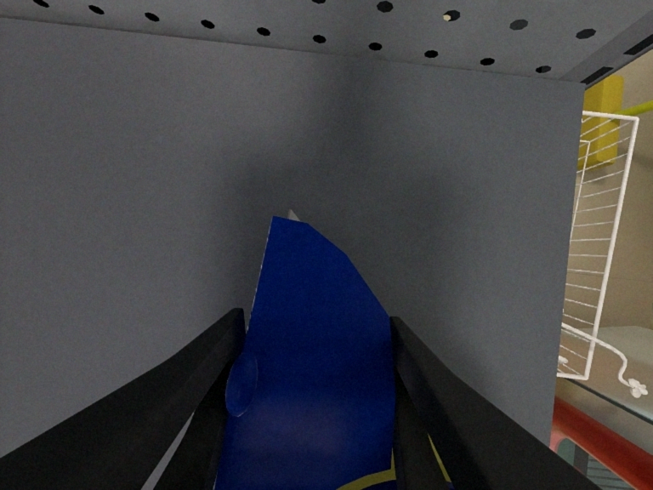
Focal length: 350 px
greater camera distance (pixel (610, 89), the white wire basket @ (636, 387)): pixel (610, 89)
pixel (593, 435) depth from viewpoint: 0.60 m
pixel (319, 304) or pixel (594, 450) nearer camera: pixel (319, 304)
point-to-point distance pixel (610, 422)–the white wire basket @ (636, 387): 0.13 m
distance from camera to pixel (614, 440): 0.56 m
